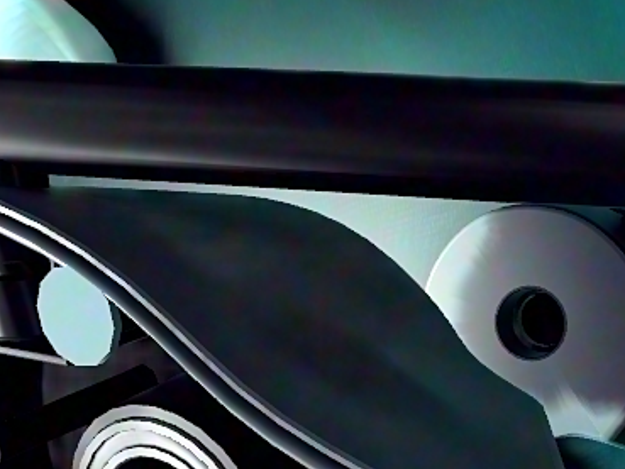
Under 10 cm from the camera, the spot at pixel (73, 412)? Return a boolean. False
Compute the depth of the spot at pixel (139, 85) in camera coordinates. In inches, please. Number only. 3.7
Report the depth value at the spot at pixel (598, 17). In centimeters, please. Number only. 36.8
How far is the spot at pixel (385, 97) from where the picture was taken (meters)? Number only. 0.082
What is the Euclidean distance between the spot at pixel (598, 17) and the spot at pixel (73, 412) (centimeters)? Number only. 33.5
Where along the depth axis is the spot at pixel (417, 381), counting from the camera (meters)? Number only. 0.095
